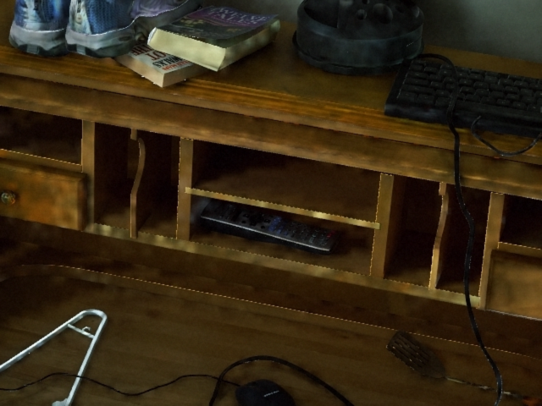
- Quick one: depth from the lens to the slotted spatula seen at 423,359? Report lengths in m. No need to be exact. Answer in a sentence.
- The depth of the slotted spatula seen at 423,359 is 2.6 m.
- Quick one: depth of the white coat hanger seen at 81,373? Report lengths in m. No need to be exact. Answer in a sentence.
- The depth of the white coat hanger seen at 81,373 is 2.5 m.
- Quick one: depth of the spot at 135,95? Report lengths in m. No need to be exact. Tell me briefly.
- The depth of the spot at 135,95 is 2.4 m.
